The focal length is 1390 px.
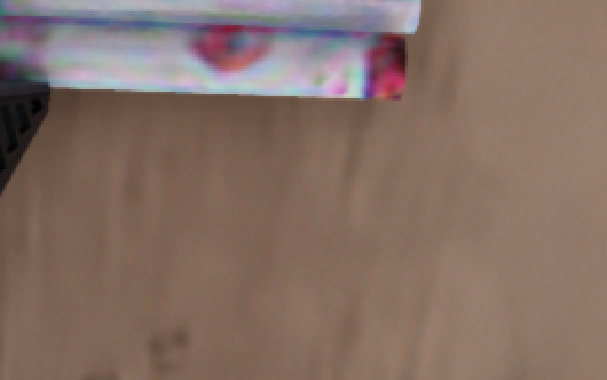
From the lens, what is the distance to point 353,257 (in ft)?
0.829

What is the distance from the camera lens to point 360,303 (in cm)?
25.4

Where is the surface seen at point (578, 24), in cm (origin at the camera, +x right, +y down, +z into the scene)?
(5.1, -3.1, 25.4)

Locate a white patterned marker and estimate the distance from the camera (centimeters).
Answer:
(324, 51), 21.1 centimeters

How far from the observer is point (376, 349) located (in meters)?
0.255

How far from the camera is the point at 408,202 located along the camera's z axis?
0.253 metres

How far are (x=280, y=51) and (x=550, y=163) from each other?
69 mm

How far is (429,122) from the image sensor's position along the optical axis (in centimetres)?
25.2

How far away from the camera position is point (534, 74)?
0.833ft

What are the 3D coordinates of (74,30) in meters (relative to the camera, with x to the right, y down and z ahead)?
(-0.034, -0.024, 0.208)

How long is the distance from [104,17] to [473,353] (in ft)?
0.314

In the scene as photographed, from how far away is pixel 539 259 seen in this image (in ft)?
0.848

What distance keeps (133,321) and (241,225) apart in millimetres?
25

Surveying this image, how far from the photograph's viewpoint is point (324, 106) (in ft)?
0.815
